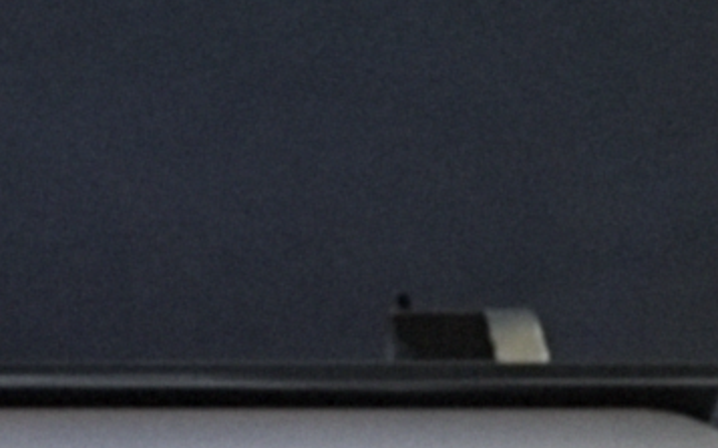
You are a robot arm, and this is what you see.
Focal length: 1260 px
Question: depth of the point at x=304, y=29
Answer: 282 mm

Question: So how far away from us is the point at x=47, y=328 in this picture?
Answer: 338 mm

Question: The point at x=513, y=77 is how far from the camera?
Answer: 295 mm

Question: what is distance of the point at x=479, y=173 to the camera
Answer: 314 mm

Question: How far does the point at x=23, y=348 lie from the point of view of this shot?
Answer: 343 mm

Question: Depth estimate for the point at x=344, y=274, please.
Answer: 333 mm

